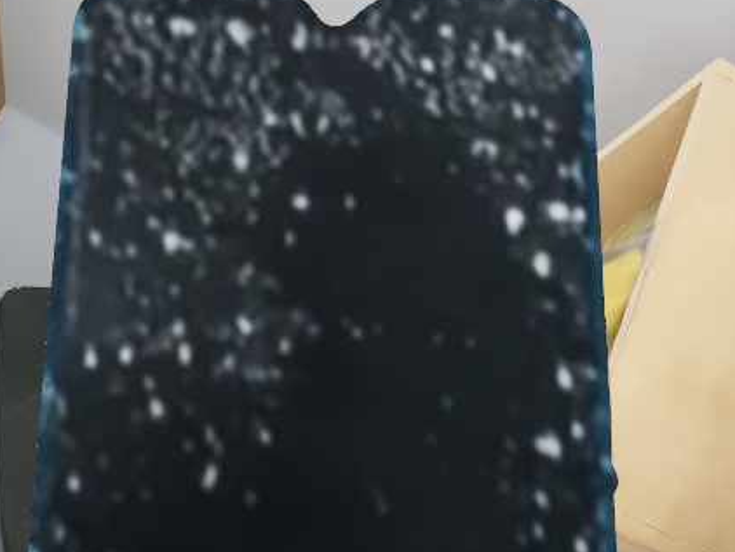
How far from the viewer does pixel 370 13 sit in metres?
0.156

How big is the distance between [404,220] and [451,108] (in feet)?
0.058

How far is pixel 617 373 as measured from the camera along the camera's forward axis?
53.1 centimetres

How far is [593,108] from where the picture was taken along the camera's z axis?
15.5cm

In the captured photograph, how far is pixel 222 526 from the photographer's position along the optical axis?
0.438 ft

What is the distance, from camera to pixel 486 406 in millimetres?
141

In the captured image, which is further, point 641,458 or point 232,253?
point 641,458

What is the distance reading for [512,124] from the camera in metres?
0.153

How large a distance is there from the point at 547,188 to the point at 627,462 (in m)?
0.395

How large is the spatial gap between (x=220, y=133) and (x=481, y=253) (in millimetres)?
39

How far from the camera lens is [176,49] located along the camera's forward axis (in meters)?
0.152

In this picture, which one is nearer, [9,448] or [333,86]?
[333,86]

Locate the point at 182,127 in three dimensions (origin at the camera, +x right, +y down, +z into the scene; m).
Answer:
(-0.025, -0.020, 0.148)

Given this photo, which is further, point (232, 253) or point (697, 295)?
point (697, 295)

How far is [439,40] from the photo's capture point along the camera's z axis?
0.511ft

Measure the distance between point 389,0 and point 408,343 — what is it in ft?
0.164

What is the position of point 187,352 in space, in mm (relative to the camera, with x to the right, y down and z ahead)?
(-23, 10, 139)
